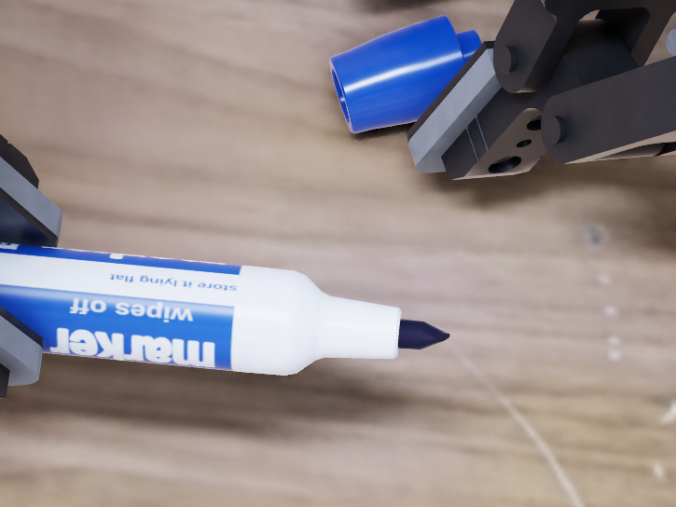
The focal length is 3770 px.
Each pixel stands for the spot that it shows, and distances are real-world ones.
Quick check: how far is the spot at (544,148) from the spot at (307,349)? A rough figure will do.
Approx. 0.08 metres
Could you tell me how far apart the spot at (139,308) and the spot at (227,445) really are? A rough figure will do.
Approx. 0.07 metres
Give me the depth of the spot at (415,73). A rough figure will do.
Approx. 0.71 metres
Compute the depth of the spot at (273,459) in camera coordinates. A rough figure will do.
Approx. 0.70 metres
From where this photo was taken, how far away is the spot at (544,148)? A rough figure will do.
Approx. 0.69 metres
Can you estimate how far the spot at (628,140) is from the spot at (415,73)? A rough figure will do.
Approx. 0.08 metres
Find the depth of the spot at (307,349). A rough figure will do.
Approx. 0.64 metres
